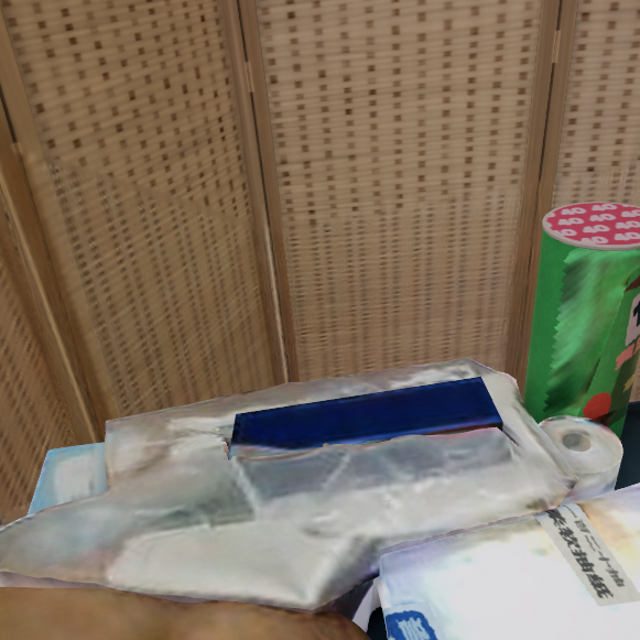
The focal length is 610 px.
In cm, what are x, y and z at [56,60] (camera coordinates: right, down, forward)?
(-28.8, -28.4, 67.1)

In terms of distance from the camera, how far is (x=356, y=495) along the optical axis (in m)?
0.322

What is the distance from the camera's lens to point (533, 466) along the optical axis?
351 mm

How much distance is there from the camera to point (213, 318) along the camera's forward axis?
40.34 inches

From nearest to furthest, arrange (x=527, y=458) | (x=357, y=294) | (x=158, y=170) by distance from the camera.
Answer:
(x=527, y=458)
(x=158, y=170)
(x=357, y=294)

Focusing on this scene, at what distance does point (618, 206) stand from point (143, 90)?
620 mm

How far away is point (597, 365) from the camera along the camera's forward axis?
0.406 metres

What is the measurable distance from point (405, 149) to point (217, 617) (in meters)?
0.908

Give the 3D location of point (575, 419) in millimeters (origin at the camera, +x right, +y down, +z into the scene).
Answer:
(181, 71, 429)

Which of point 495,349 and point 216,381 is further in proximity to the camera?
point 495,349

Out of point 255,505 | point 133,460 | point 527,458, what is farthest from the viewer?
point 133,460

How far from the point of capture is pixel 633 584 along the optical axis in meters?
0.289

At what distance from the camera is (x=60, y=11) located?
0.666m

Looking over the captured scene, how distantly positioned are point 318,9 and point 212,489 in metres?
0.835

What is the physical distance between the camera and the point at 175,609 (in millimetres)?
273

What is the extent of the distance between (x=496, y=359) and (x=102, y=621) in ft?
3.602

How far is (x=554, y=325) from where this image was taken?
409 mm

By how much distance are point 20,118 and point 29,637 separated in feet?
1.802

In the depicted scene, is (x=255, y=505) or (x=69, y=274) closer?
(x=255, y=505)

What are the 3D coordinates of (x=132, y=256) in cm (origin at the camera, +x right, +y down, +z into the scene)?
(-25.5, -8.6, 82.5)

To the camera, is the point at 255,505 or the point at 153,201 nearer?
the point at 255,505

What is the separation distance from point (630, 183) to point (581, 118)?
0.148 m

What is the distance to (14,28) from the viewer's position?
0.620m
